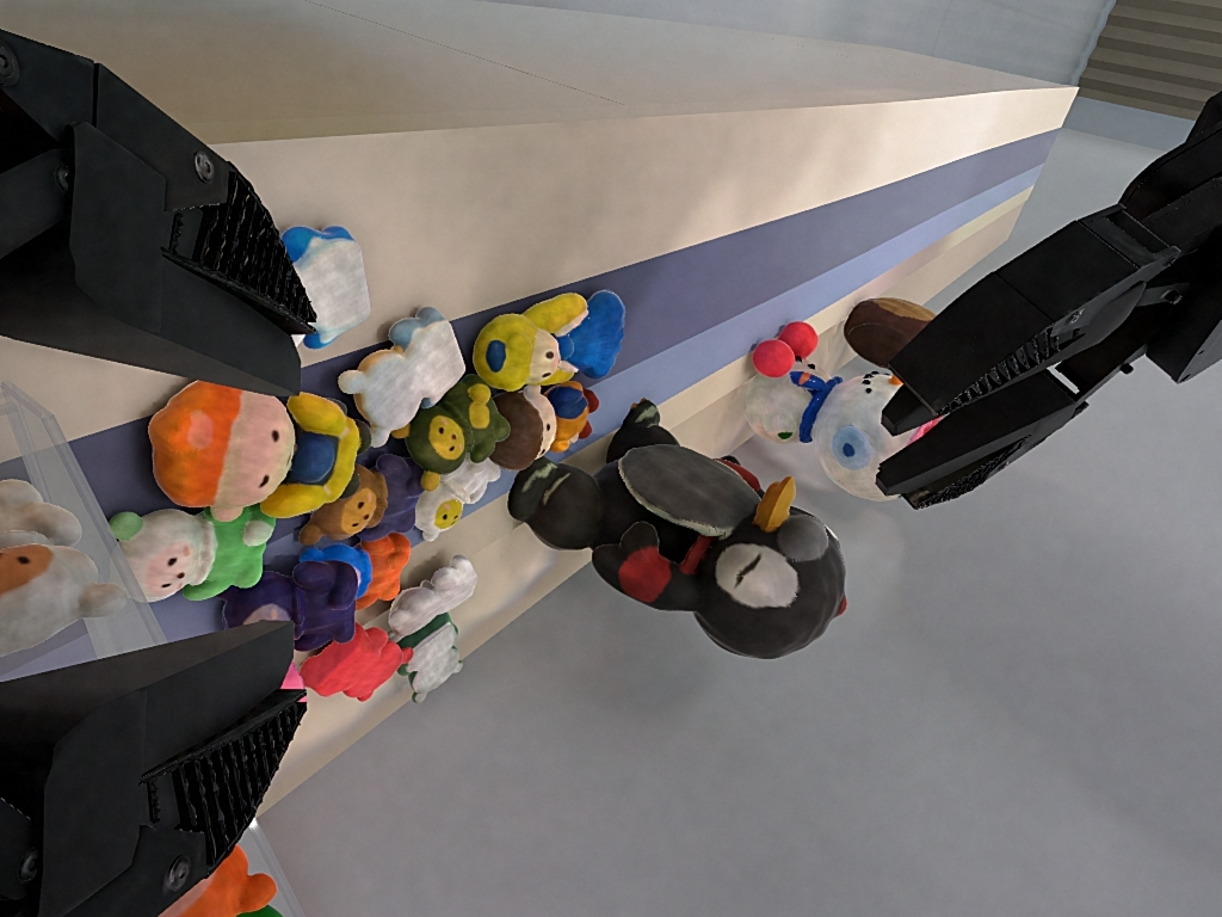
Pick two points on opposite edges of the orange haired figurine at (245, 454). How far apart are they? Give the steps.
True size: about 6.7 cm
Edge pixels: (151, 444), (354, 466)
Apparent size = sqrt((354 - 151)^2 + (466 - 444)^2) = 204 px
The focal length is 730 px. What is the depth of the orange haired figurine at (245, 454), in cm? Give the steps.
Distance from the camera = focal length * true size / apparent size = 730 * 6.7 / 204 = 24.0 cm
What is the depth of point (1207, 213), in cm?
24.2
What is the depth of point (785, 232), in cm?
60.1
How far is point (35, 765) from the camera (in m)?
0.097
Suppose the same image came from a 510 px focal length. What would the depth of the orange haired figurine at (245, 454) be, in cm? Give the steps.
Distance from the camera = focal length * true size / apparent size = 510 * 6.7 / 204 = 16.8 cm
